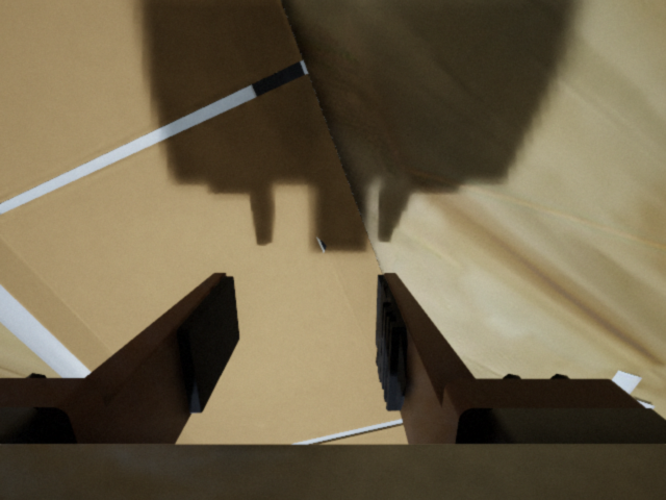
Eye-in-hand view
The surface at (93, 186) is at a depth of 14 centimeters.
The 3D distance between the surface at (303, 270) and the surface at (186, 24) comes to 11 centimeters.
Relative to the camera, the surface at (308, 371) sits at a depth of 19 centimeters.
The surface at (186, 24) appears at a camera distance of 11 centimeters.
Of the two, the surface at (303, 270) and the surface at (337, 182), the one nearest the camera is the surface at (337, 182).
